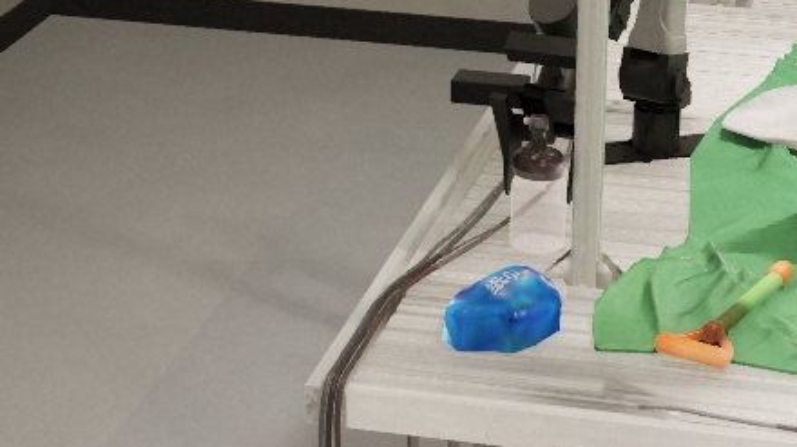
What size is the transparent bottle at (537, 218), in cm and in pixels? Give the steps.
Actual size ≈ 8.8 cm
Edges: (537, 253), (539, 180)
Size in pixels = √((539 - 537)² + (253 - 180)²) = 73 px
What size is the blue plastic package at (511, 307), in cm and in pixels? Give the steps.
Actual size ≈ 12.6 cm
Edges: (447, 305), (561, 310)
Size in pixels = √((561 - 447)² + (310 - 305)²) = 114 px
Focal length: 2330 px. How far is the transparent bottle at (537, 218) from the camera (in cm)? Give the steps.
Distance = focal length · actual size / size in pixels = 2330 · 8.8 / 73 = 280.9 cm
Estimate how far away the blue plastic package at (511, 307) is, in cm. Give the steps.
Distance = focal length · actual size / size in pixels = 2330 · 12.6 / 114 = 257.5 cm
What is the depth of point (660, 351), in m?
2.486
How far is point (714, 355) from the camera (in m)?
2.450
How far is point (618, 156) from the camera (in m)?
3.031
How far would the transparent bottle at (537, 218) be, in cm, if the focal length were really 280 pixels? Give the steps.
Distance = focal length · actual size / size in pixels = 280 · 8.8 / 73 = 33.8 cm
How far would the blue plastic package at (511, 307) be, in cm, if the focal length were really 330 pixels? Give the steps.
Distance = focal length · actual size / size in pixels = 330 · 12.6 / 114 = 36.5 cm
